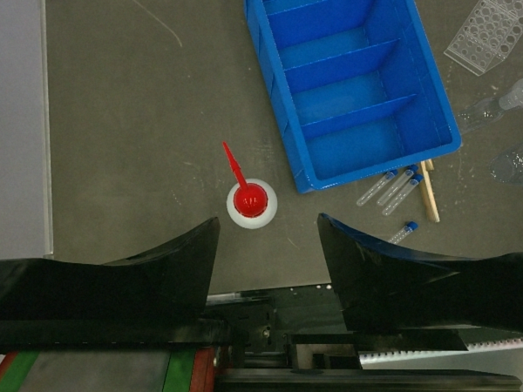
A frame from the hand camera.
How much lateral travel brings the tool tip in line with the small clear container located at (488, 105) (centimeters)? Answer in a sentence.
That's 32.4 cm to the right.
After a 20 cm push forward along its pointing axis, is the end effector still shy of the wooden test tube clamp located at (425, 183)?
Nope.
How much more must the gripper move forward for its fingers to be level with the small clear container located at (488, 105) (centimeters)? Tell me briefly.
19.1 cm from the fingertips.
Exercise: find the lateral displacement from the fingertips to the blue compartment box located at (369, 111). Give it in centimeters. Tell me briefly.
Approximately 15.2 cm to the right.
